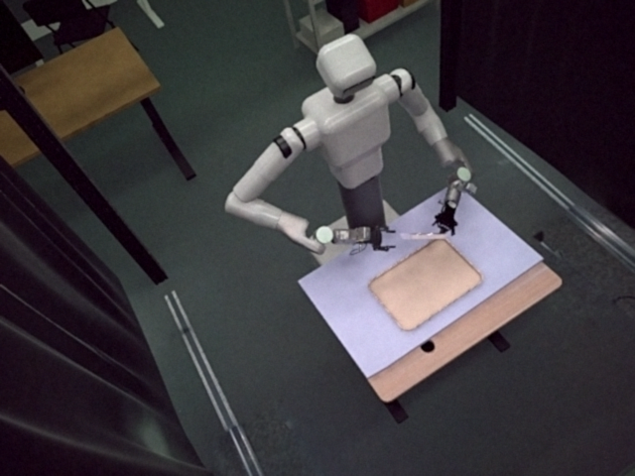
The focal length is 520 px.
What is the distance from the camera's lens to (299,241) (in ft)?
5.99

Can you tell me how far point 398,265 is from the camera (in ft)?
6.76

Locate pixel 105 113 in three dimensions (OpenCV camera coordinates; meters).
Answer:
(-1.102, -0.648, 2.721)

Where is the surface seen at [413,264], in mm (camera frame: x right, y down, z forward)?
(376, 103, 2053)

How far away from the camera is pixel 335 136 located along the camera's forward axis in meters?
1.72

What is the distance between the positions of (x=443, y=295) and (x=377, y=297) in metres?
0.24

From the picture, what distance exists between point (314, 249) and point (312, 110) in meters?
0.47

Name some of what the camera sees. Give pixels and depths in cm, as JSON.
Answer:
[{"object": "beige rectangular tray", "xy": [448, 277], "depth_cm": 199.2}]

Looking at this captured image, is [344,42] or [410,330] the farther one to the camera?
[410,330]

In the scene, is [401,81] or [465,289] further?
[465,289]

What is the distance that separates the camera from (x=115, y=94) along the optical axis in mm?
2799

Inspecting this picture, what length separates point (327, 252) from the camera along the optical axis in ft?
8.52

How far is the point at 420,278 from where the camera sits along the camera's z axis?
201.3 cm

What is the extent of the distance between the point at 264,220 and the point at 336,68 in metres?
0.58

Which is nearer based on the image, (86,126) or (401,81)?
(401,81)

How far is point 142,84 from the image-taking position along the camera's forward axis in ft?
9.20

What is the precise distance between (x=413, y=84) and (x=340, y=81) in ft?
1.26

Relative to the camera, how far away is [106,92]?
2.83 meters
